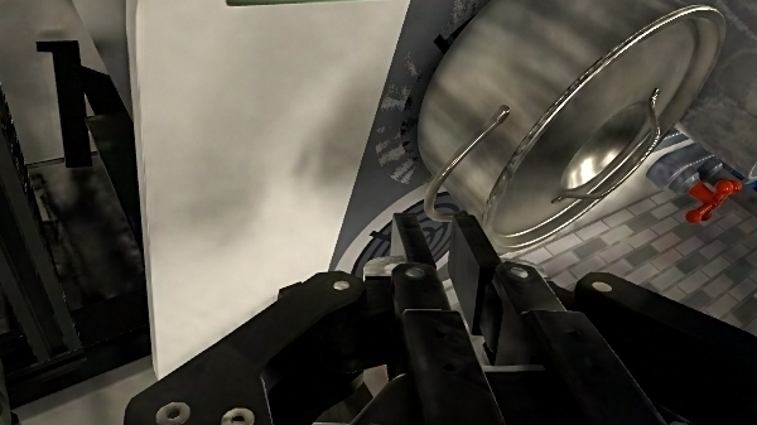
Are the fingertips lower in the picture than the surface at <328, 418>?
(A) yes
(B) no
(B)

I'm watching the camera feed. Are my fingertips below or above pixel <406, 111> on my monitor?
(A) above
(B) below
(B)

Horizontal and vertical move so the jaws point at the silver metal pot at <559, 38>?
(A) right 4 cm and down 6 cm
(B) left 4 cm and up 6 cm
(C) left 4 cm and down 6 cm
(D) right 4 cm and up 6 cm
(D)

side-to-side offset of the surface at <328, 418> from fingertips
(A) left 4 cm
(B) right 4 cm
(A)

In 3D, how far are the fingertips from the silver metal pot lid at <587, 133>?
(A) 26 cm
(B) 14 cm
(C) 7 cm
(C)

